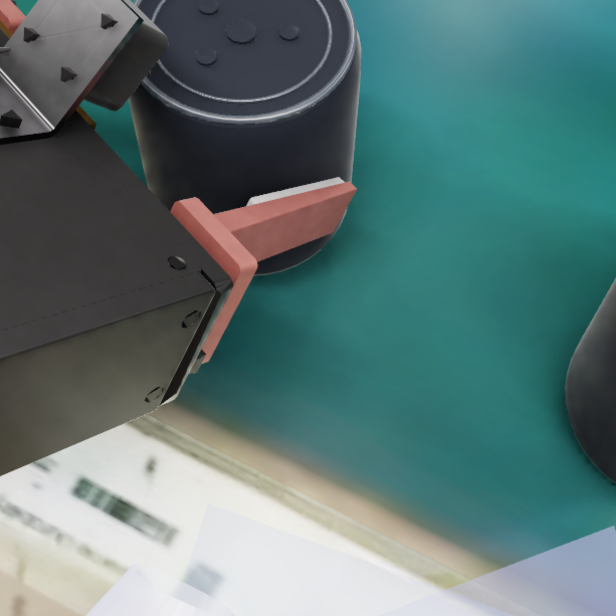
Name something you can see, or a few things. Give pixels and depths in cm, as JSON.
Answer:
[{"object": "translucent plastic sheet", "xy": [578, 574], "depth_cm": 29.6}]

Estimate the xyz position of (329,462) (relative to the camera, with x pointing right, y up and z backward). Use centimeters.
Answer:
(0.7, -4.9, -32.1)

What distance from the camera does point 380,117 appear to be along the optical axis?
0.385 m

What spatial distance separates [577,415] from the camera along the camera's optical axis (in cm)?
31.2

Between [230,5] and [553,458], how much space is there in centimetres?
17.5

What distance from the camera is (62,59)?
0.786ft

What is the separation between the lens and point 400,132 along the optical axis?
0.382m

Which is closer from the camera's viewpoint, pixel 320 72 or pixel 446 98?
pixel 320 72

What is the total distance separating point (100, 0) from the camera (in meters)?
0.236

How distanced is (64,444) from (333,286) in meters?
0.140

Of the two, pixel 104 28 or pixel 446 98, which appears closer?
pixel 104 28

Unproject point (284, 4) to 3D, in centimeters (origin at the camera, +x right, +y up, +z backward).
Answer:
(-0.7, 8.9, -28.9)

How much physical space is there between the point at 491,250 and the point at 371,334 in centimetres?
5.6

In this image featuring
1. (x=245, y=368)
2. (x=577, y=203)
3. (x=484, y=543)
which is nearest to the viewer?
(x=484, y=543)

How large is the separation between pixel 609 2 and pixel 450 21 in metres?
0.071

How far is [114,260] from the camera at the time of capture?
21.9cm

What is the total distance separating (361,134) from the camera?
1.251 ft

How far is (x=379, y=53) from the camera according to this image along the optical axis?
400 millimetres
